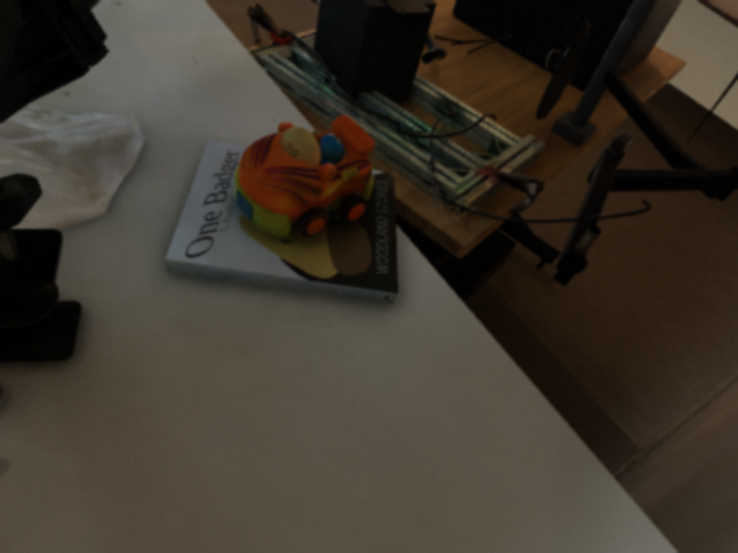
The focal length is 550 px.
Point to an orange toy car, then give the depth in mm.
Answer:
(325,171), 441 mm

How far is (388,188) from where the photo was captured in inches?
21.29

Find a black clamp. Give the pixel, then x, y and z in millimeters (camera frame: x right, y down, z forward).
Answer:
[25, 268], at (-198, -5, 324)

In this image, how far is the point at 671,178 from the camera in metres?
0.75

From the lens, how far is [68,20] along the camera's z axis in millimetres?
415

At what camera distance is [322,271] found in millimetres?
450

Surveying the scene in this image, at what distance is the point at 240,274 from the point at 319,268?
6.2 cm

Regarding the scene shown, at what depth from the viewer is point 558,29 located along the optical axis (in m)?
1.25

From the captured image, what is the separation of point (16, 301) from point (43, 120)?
243 millimetres

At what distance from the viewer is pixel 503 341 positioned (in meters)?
1.88

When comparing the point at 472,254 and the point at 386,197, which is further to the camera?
the point at 472,254

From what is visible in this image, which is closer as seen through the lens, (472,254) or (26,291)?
(26,291)

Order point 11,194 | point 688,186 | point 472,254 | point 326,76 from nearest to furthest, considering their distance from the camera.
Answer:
point 11,194
point 688,186
point 326,76
point 472,254

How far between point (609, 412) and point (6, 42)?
183.7 cm

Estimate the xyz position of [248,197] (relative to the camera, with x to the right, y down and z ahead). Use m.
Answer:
(-0.098, -0.065, 0.451)

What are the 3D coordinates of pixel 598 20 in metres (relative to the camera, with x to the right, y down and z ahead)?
(0.503, -0.559, 1.181)

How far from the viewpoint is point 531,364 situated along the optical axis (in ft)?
6.04

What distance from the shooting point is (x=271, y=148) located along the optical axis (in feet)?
1.48

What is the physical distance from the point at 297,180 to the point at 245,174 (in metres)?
0.05
